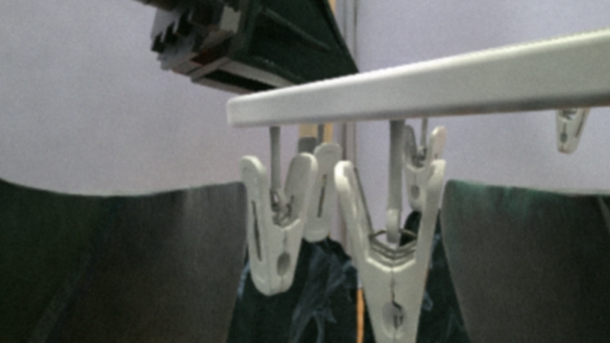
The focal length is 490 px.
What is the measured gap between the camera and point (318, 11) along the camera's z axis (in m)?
0.234

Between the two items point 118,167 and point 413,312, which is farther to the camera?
point 118,167

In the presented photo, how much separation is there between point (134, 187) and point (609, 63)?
610 mm

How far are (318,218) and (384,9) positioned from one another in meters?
0.677

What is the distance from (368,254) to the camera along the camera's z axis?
0.449ft

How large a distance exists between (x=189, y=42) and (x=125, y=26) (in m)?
0.424

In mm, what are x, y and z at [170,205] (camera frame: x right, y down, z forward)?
(-17, 4, 64)

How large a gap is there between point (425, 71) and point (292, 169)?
0.107m

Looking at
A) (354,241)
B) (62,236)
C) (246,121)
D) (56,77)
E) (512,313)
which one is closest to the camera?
(62,236)

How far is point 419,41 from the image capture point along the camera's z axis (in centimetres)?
82.0

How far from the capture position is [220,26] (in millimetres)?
182

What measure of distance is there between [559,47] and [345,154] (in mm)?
867

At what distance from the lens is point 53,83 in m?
0.529

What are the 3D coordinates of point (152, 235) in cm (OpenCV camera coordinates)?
(-1.7, 0.7, 5.9)

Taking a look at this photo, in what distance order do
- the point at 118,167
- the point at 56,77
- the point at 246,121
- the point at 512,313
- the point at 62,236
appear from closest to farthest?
the point at 62,236, the point at 512,313, the point at 246,121, the point at 56,77, the point at 118,167

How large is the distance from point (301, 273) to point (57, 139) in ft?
1.253

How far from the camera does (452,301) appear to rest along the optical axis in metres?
0.324

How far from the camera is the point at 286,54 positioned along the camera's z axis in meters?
0.225

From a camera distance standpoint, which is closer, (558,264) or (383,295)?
(558,264)

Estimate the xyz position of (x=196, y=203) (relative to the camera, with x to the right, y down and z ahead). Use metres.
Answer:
(-0.016, 0.005, 0.077)

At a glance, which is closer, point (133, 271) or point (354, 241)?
point (133, 271)

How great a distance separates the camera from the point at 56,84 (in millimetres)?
532

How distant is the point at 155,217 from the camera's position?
0.196ft
